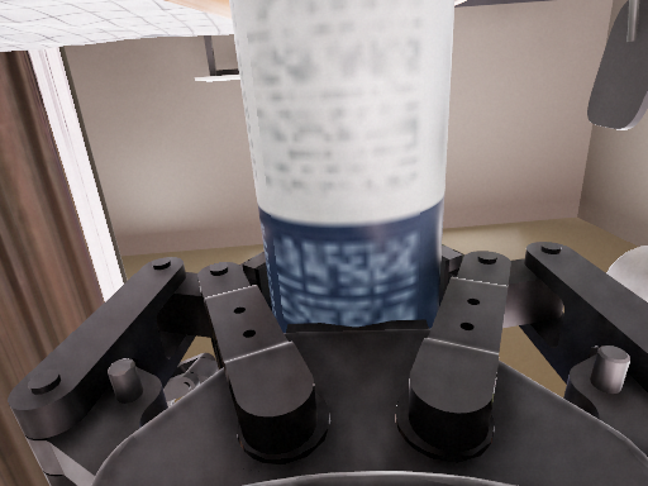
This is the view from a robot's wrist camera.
Question: Compute the depth of the surface at [325, 105] in camera coordinates.
A) 152 mm
B) 74 mm
Answer: B

Question: I want to know how far the surface at [46, 232] is from the camera.
A) 730 mm
B) 1131 mm
C) 471 mm
Answer: A

Question: How far are the surface at [41, 318] and the surface at [132, 12] from each other?
A) 353 mm
B) 544 mm
Answer: B

Question: I wonder if the surface at [52, 62] is further away from the camera than the surface at [389, 184].
A) No
B) Yes
Answer: B

Question: What's the depth to the surface at [522, 413]?
A) 65 mm
B) 110 mm
Answer: A

Question: Is the surface at [132, 12] or the surface at [41, 318] the nearer one?
A) the surface at [132, 12]
B) the surface at [41, 318]
Answer: A

Question: How much distance lies between the surface at [522, 413] and the surface at [325, 105], point to point?
A) 36 mm
B) 61 mm
Answer: B

